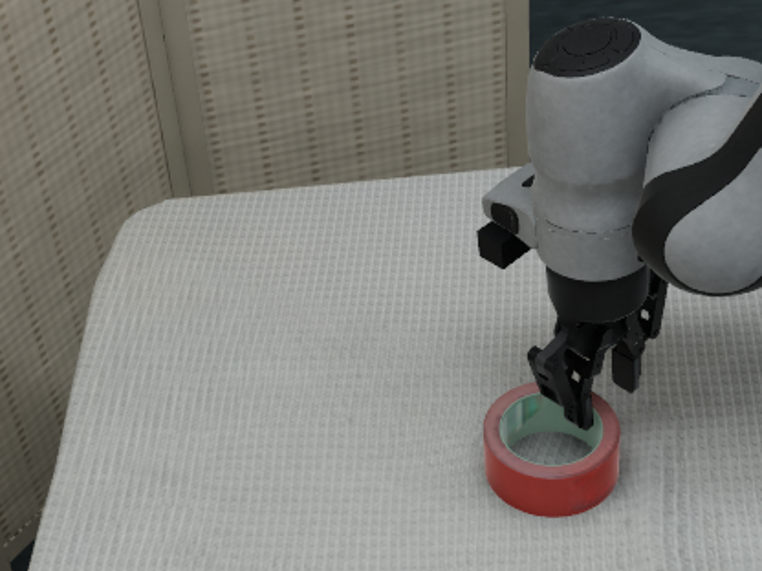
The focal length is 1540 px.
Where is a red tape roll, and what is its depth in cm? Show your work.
Pixel: (579, 485)
Edges: (483, 447), (619, 453)
Apparent size = √((619 − 483)² + (453 − 447)²) = 136 px
True size ≈ 10.3 cm
Distance from the camera = focal length × true size / apparent size = 1540 × 10.3 / 136 = 116.6 cm
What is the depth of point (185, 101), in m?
2.099
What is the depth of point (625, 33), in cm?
101.4
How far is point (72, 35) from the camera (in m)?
1.897
